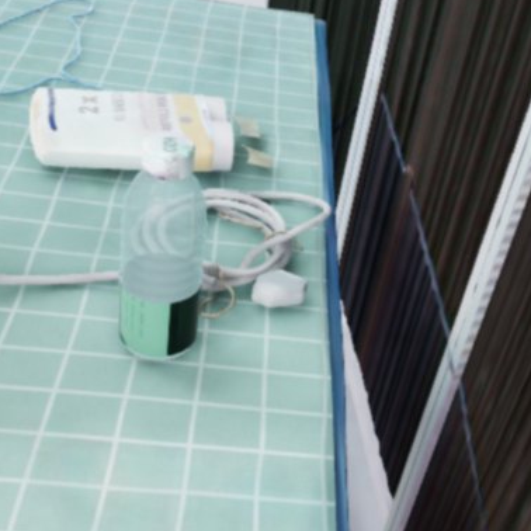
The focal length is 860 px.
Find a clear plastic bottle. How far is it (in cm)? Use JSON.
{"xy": [165, 285], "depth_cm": 58.6}
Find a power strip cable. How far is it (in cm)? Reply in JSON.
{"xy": [108, 277], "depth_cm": 68.4}
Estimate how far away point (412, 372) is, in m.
1.171
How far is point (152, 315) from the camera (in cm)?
59.9
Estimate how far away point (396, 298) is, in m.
1.252
